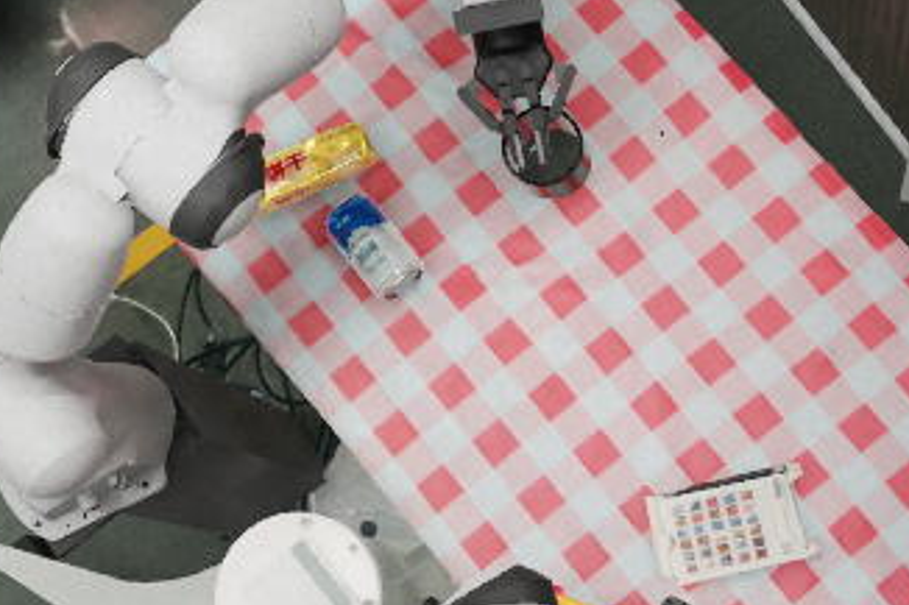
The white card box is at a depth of 7.2 ft.
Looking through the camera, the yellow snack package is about 7.5 ft away.
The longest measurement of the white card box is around 0.5 ft.
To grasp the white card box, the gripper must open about 0.3 ft.
